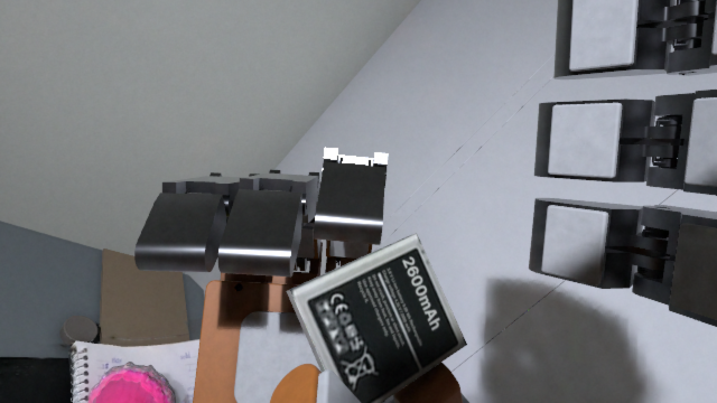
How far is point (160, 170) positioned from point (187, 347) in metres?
0.74

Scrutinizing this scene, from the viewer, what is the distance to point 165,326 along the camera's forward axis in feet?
1.94

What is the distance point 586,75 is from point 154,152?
1.15m

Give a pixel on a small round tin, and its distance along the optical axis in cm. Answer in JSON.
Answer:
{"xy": [75, 333], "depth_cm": 49.1}

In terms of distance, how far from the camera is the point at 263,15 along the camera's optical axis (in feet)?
3.35

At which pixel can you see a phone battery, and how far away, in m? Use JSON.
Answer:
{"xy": [391, 292], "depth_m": 0.186}

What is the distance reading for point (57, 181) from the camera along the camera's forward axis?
1.09m

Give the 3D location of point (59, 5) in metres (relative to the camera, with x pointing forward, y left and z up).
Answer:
(0.872, 0.582, 0.383)

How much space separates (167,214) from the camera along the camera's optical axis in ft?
0.64

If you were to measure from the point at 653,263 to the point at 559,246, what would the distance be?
3.0cm

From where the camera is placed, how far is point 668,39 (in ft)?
0.48

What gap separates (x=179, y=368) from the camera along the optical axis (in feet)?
1.75

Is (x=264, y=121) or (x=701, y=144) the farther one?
(x=264, y=121)

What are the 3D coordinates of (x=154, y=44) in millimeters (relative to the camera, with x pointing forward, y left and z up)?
(976, 446, 344)

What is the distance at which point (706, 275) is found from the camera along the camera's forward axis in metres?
0.13

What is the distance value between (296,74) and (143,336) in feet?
2.52

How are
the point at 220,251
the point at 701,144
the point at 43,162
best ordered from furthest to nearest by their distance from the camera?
1. the point at 43,162
2. the point at 220,251
3. the point at 701,144

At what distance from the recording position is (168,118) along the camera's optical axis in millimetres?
1092

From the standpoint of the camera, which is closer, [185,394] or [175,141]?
[185,394]
